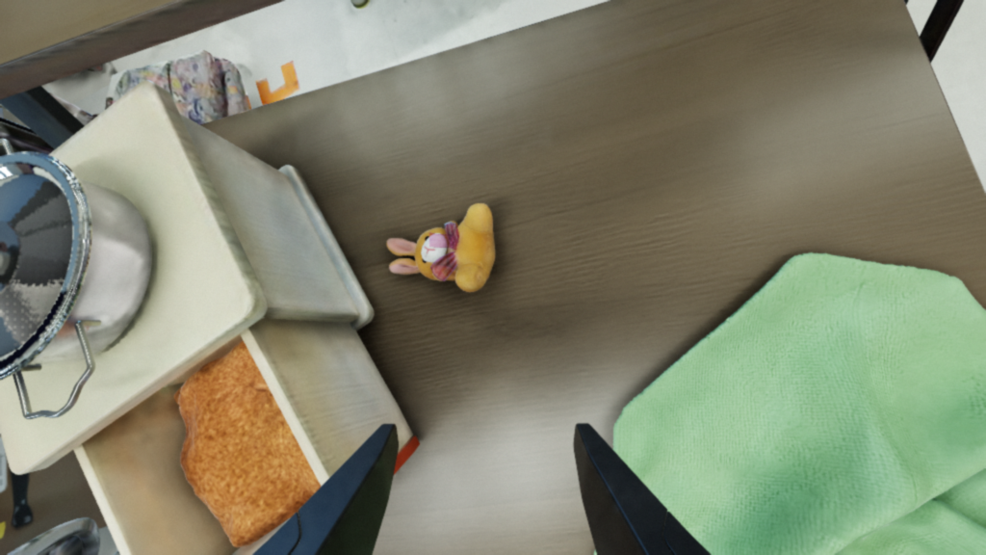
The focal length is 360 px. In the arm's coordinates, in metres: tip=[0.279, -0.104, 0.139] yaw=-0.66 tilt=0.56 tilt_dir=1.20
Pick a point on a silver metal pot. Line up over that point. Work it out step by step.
Silver metal pot: pixel (94, 313)
Where the gripper would land: (523, 377)
Offset right in the picture ≈ -0.170 m
Offset up in the picture ≈ 0.039 m
Picture right, in the arm's axes = (cos(yaw), sin(yaw)) = (cos(-0.66), sin(-0.66)) = (0.790, -0.613)
Picture up, in the arm's axes = (-sin(yaw), cos(yaw)) = (0.613, 0.790)
Move = offset right × picture right + offset up × picture up = -0.170 × (0.790, -0.613) + 0.039 × (0.613, 0.790) = (-0.110, 0.135) m
Goal = tip + move = (0.279, -0.104) + (-0.110, 0.135) = (0.169, 0.031) m
Distance to move = √((-0.110)² + 0.135²) = 0.174 m
Already lined up (within 0.02 m)? 0.174 ≥ 0.02, so no
